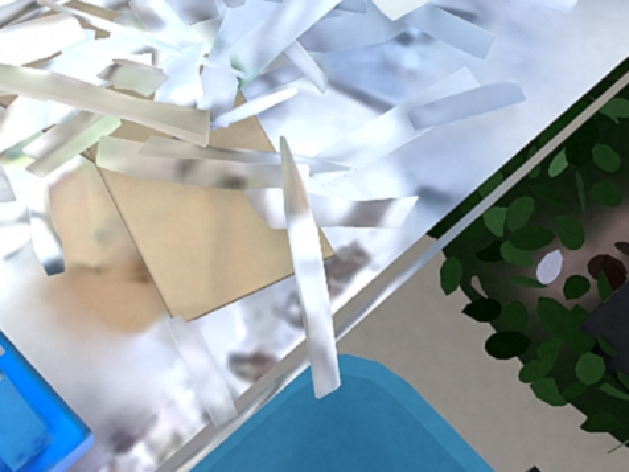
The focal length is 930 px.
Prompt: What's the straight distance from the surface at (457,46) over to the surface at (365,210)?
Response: 10.5 cm

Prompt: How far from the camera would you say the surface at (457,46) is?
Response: 42.2 cm

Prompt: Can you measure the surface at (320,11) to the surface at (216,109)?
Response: 6.1 cm

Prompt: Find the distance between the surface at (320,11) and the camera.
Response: 37.1 cm

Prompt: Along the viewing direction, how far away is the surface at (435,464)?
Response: 82.3 cm

